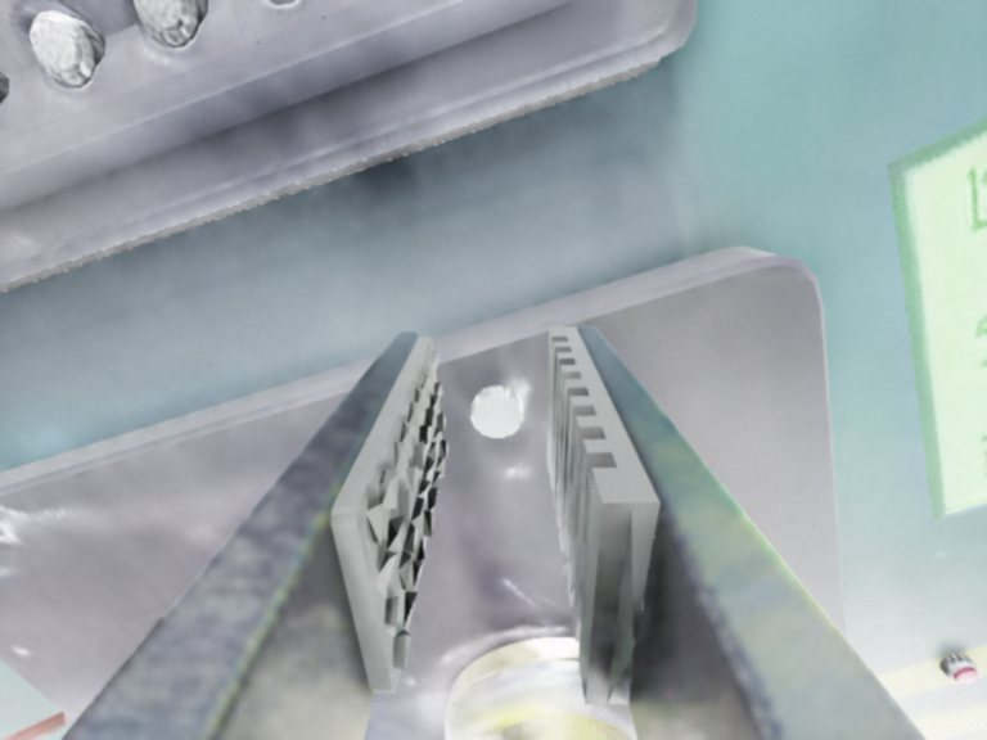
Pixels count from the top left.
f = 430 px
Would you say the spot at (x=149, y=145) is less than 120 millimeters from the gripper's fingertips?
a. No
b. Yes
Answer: b. Yes
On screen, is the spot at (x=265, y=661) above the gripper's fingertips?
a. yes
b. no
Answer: b. no
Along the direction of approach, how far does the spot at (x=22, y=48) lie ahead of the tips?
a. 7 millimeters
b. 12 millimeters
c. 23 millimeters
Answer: c. 23 millimeters
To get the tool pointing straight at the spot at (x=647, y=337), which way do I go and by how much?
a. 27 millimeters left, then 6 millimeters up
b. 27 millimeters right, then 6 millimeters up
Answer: b. 27 millimeters right, then 6 millimeters up
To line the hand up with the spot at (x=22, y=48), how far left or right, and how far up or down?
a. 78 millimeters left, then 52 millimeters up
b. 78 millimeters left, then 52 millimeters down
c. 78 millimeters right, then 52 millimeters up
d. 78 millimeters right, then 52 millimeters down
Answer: a. 78 millimeters left, then 52 millimeters up
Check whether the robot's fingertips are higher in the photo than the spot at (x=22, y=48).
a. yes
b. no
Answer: b. no
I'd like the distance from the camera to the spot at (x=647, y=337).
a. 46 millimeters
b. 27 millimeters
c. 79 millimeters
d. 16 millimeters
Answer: c. 79 millimeters
